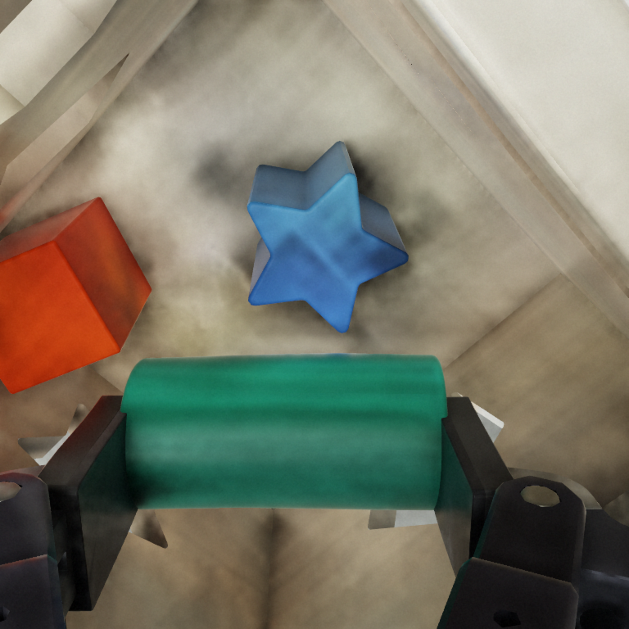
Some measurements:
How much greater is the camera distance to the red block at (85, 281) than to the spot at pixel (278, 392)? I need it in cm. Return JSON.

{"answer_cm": 2.9}

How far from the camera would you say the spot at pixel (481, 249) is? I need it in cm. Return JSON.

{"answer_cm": 19.2}

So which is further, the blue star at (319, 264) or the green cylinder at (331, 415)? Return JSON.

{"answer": "blue star"}

